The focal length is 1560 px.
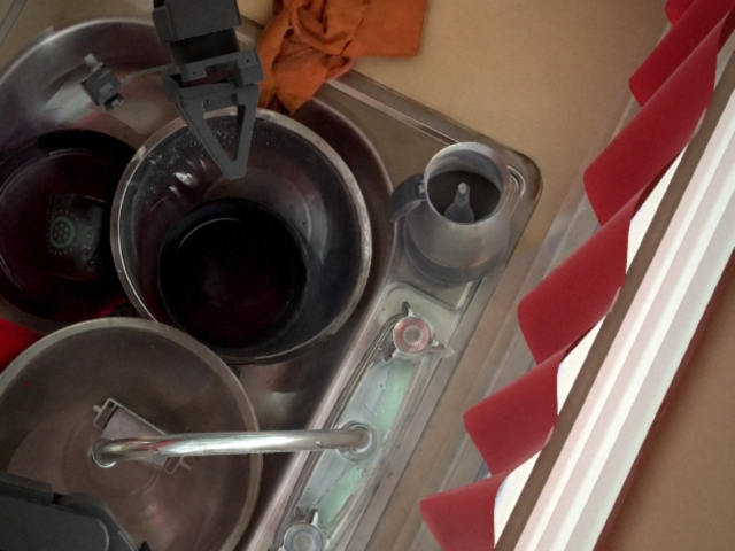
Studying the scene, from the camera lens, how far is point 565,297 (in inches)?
30.21

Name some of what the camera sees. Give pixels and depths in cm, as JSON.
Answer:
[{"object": "tap knob", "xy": [409, 338], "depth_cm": 140.6}, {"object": "pale rectangular slab", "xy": [117, 420], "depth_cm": 156.6}, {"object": "dark printed cup", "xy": [64, 255], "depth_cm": 154.9}, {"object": "metallic coffee pot", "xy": [464, 178], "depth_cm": 143.0}, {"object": "chrome tap spout", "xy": [215, 441], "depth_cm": 124.7}]

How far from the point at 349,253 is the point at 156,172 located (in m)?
0.204

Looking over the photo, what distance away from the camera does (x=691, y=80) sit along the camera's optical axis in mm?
679

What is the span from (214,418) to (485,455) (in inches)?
27.79

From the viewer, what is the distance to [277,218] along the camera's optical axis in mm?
1516

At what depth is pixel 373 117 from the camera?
1.511 meters

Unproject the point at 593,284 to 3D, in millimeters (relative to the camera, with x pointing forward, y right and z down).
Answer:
(698, 101, 4)

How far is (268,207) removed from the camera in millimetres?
1493

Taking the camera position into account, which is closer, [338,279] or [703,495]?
[703,495]

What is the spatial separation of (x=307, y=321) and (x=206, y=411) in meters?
0.141

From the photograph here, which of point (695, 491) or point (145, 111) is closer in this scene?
point (695, 491)

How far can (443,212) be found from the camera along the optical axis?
4.678 ft

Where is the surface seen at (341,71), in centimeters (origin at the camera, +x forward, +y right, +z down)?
(150.4, -2.5, -19.6)

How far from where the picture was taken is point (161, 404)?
1584mm

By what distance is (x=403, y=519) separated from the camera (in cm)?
144.2

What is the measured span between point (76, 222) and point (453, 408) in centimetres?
41.8
